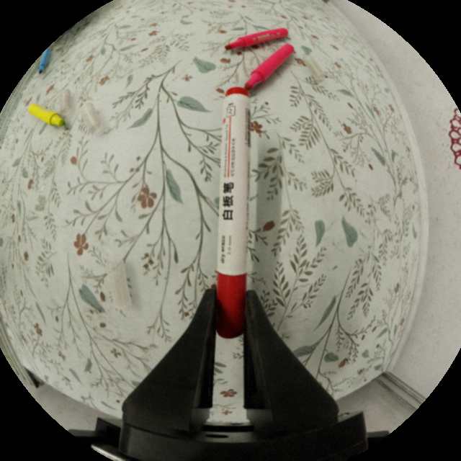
Do you know how far the fingertips are from the yellow pen at [61, 122]? No need to be exact.
=> approx. 9 inches
How far is the red pen at [282, 55] in front of your fingers, counting only the gripper's forward direction? No need to be exact.
=> approx. 6 inches
whats the distance gripper tips -> the white pen at [235, 147]
No need to be exact.
=> approx. 3 inches
Relative to the hand, does the red pen at [282, 55] fall on the left or right?
=> right
What forward advance puts the fingertips level with the clear pen cap at [318, 73]? No need to be exact.
=> approx. 6 inches
